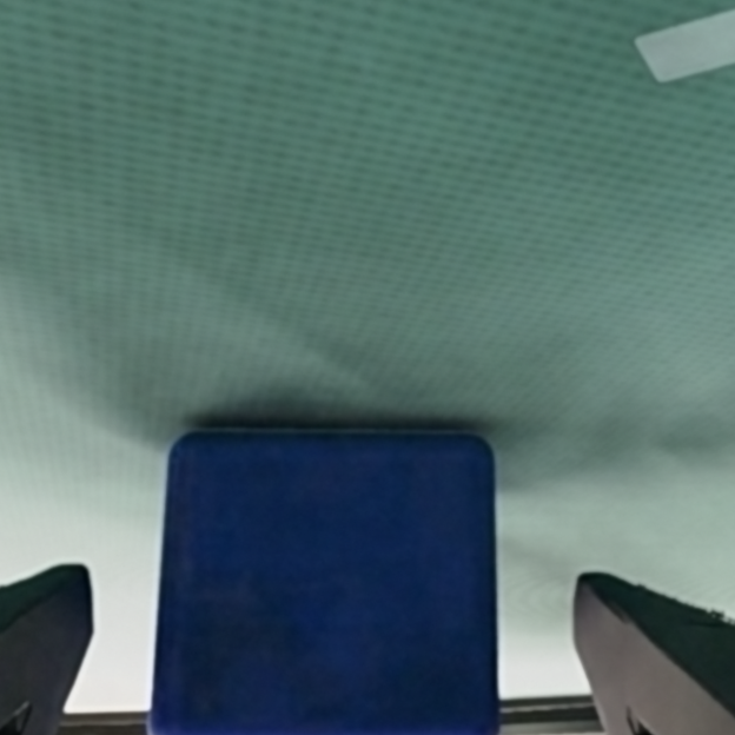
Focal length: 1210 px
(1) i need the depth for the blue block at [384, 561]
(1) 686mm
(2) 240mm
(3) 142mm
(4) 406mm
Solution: 3
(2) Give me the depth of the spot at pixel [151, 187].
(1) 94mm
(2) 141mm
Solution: 1
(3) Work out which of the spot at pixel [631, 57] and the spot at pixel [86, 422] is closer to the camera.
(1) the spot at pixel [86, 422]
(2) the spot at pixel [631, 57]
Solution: 2
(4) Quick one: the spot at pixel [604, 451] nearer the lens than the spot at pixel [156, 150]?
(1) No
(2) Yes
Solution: 1
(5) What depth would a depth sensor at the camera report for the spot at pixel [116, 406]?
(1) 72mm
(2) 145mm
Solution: 2
